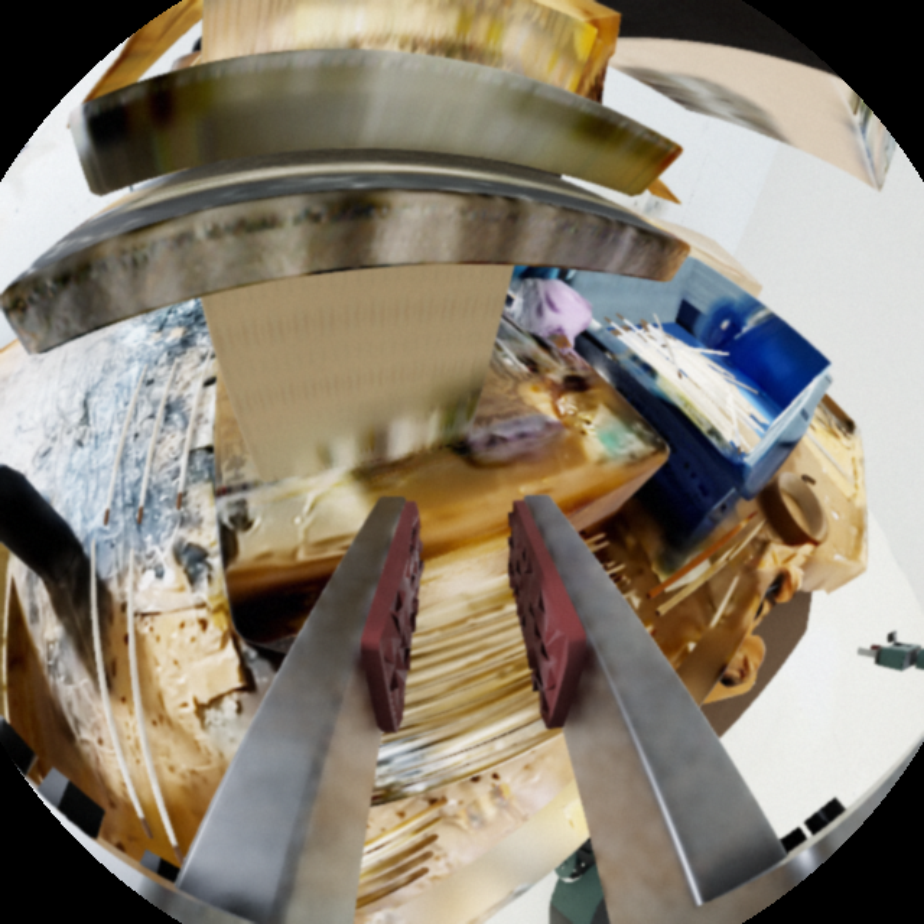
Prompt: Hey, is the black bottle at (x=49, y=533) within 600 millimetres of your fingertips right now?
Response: yes

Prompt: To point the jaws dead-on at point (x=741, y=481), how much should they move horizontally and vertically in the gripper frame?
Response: 210 millimetres right, 39 millimetres down

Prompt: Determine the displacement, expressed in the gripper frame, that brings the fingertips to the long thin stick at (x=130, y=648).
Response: 197 millimetres left, 110 millimetres down, 41 millimetres forward

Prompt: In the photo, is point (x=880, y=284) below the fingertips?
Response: no

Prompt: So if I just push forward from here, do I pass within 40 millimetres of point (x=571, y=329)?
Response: no

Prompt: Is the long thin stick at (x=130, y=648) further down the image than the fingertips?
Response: yes

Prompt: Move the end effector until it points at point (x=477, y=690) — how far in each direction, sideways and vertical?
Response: 8 millimetres right, 126 millimetres down

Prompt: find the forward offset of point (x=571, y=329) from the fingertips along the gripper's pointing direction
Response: about 184 millimetres

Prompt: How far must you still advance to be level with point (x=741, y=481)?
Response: about 141 millimetres

